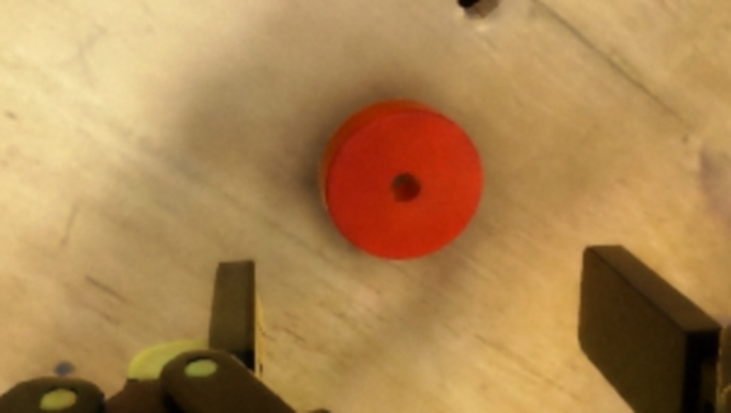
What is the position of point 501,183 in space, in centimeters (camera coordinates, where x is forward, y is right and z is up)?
(21.1, 3.2, 0.6)

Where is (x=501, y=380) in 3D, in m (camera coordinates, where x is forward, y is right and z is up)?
(0.230, 0.034, -0.044)

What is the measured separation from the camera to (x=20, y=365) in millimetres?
209

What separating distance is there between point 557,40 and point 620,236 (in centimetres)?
5.3

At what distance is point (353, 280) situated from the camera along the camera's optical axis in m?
0.214

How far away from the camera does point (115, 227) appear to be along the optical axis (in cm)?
20.0

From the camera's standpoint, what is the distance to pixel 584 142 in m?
0.210

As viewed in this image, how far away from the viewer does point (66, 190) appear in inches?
7.66

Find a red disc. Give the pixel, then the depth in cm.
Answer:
(343, 183), 19.4 cm

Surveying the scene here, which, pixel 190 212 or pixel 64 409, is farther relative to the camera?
pixel 190 212

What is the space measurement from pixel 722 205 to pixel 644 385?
0.089m

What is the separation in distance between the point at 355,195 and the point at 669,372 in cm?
7.8

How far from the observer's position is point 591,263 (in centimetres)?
16.5

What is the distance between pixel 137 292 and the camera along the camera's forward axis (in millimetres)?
207

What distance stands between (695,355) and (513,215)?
8.2cm

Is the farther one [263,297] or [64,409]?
[263,297]

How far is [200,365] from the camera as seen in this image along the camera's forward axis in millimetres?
118
